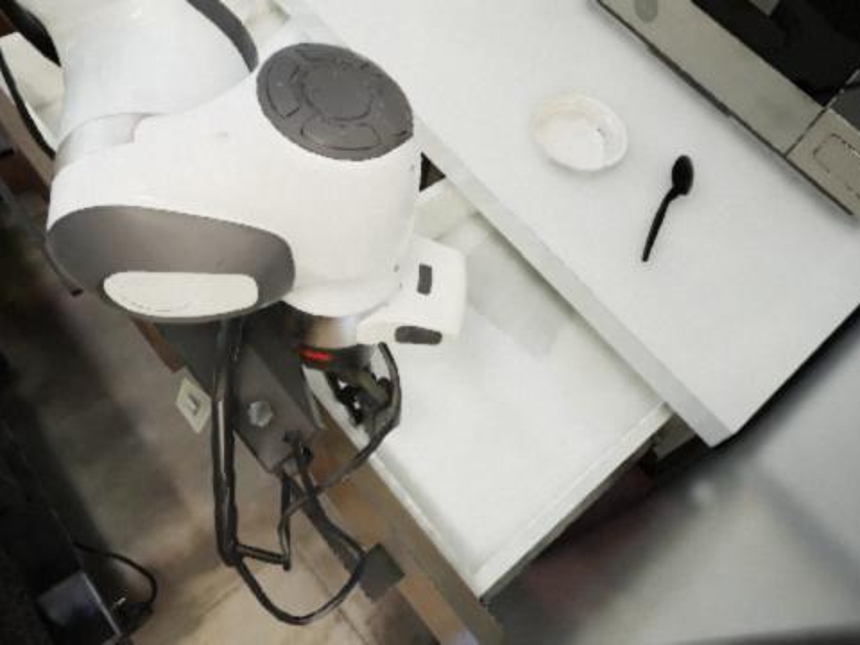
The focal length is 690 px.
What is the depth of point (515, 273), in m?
0.763
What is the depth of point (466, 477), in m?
0.648
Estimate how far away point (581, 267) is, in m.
0.596
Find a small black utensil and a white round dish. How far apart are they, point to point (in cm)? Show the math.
Small black utensil: at (683, 169), depth ≈ 64.5 cm
White round dish: at (568, 131), depth ≈ 66.9 cm
Offset across the image ≈ 11.2 cm
Depth offset = 66.9 - 64.5 = 2.4 cm
Straight-line distance = √(offset across the image² + depth offset²) = √(11.2² + 2.4²) = 11.5 cm
